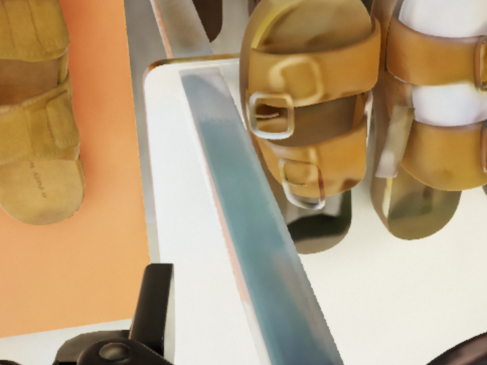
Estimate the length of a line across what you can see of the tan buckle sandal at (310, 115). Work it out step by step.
True span: about 9.9 cm
Endpoints: (241, 108), (370, 121)
Span in pixels = sqrt((370 - 241)^2 + (121 - 108)^2) = 130 px
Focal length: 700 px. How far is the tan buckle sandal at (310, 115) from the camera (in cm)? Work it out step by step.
Distance from the camera = focal length * true span / span in pixels = 700 * 9.9 / 130 = 53.3 cm
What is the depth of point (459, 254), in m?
0.748
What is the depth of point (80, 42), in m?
0.520
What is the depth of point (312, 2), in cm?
48.2
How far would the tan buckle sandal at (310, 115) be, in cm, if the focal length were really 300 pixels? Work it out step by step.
Distance from the camera = focal length * true span / span in pixels = 300 * 9.9 / 130 = 22.8 cm
